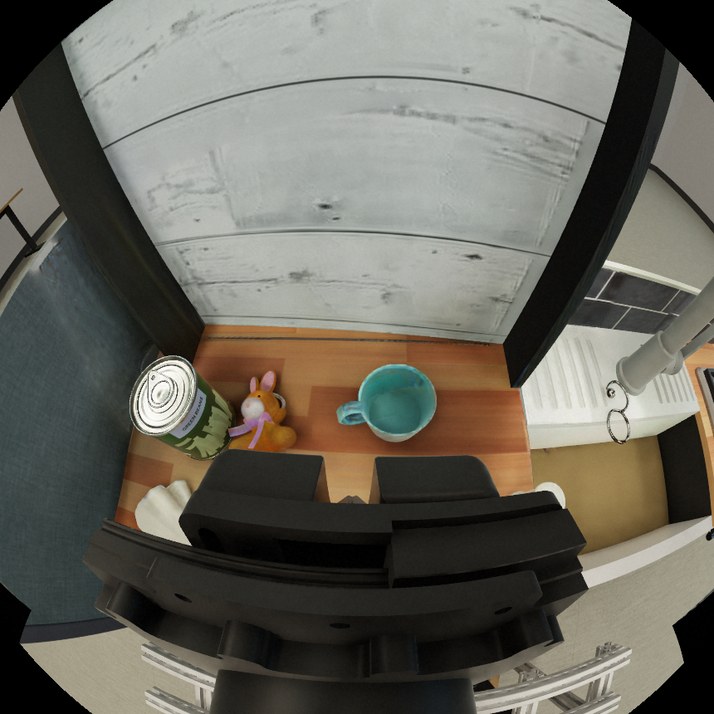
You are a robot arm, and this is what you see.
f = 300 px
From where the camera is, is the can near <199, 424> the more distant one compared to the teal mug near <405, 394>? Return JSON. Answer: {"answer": false}
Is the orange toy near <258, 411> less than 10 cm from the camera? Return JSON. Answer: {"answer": false}
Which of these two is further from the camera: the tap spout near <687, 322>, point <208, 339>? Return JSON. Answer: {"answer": "point <208, 339>"}
